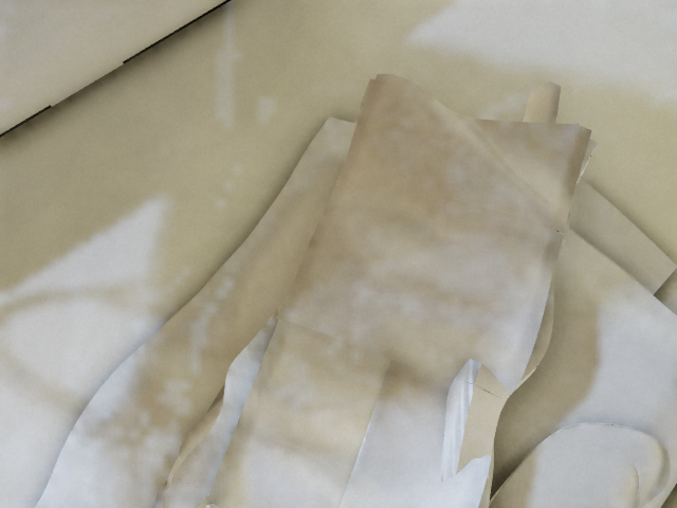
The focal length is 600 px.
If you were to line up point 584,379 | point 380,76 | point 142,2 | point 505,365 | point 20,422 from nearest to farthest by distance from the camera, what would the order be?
point 505,365, point 584,379, point 380,76, point 20,422, point 142,2

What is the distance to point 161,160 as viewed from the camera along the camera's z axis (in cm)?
37.5

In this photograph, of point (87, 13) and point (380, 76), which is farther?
point (87, 13)

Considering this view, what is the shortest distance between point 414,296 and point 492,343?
3.6 centimetres

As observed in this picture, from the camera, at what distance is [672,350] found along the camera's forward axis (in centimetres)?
27.2

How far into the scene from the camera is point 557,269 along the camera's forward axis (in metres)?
0.302

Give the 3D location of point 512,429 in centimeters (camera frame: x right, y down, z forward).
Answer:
(7.8, 7.9, 27.2)

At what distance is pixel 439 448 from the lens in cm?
24.1

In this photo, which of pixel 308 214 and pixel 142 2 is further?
pixel 142 2

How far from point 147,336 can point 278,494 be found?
0.463 ft

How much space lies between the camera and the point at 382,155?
283mm

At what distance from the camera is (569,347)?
11.14 inches

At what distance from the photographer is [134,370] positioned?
1.024 ft

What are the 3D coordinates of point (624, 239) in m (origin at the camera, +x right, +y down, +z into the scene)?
(0.152, -0.008, 0.320)

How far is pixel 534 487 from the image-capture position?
256 mm

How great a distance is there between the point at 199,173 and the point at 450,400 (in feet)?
0.688

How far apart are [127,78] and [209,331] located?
0.192 metres
